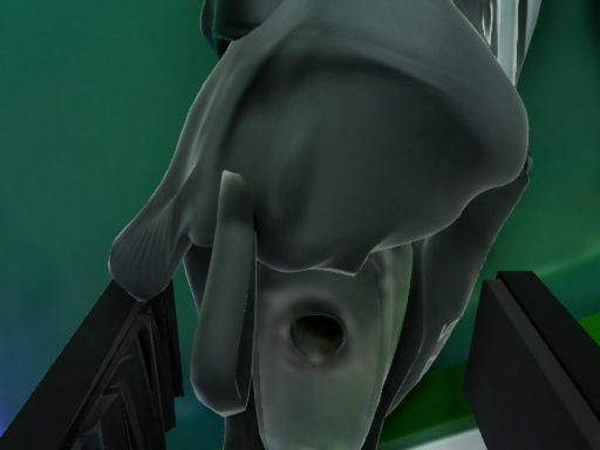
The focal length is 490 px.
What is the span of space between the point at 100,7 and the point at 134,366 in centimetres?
14.8

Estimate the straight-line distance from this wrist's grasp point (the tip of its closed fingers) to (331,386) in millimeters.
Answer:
9

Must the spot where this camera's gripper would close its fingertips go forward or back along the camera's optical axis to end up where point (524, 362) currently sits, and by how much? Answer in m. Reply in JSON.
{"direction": "back", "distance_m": 0.023}

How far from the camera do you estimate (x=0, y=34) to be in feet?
0.608

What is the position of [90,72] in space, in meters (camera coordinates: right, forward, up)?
(-0.077, 0.181, 0.056)

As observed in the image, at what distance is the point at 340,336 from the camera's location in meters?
0.097

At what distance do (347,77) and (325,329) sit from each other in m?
0.054

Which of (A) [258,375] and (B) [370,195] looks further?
(A) [258,375]

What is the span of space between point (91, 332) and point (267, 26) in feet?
0.179

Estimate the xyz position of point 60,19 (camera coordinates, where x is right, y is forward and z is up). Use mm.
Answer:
(-87, 178, 74)

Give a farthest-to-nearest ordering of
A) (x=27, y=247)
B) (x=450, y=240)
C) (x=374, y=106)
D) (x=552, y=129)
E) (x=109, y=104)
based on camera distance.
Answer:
(x=27, y=247) > (x=109, y=104) > (x=552, y=129) > (x=450, y=240) > (x=374, y=106)

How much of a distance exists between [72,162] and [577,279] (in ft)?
0.614

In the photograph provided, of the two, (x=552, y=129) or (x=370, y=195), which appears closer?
(x=370, y=195)

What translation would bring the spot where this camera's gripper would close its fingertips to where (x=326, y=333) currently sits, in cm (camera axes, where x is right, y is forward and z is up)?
(0.1, 0.5, -0.1)

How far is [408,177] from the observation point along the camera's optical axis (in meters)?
0.071

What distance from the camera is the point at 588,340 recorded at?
7.3 cm

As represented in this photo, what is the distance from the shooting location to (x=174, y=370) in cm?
9.5

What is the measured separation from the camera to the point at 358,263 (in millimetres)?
68

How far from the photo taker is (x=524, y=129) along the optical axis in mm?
87

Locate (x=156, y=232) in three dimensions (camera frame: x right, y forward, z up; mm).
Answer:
(-22, 75, -1)

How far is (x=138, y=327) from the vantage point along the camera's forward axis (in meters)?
0.076

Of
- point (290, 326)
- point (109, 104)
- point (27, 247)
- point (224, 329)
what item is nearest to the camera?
point (224, 329)

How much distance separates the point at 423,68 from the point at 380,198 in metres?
0.022

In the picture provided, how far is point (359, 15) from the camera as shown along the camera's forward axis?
0.072m

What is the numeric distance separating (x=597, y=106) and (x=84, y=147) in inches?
6.95

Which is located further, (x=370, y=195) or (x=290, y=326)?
(x=290, y=326)

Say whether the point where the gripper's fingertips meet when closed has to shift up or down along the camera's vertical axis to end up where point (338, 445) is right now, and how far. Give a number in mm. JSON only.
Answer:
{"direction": "down", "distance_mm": 22}
